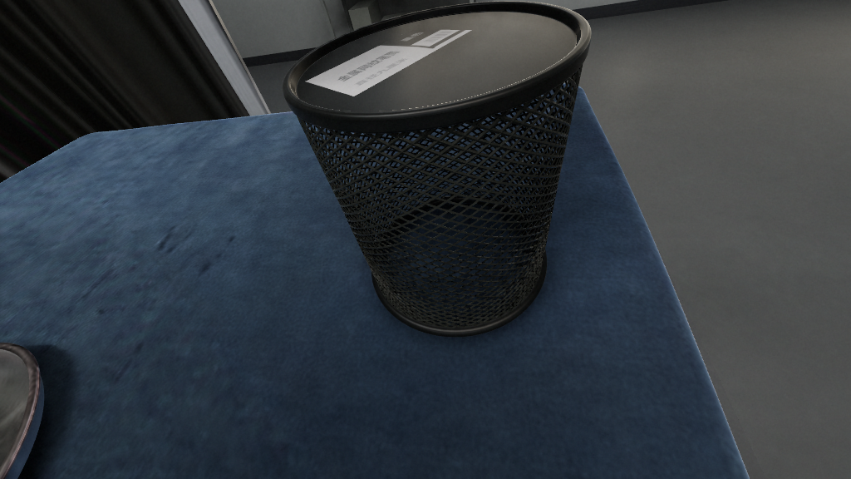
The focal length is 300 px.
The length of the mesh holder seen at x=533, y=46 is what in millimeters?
It comes to about 121 mm.
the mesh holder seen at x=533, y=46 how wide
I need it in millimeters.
Around 67 mm, I'd say.
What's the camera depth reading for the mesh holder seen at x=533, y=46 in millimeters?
Approximately 74 mm.
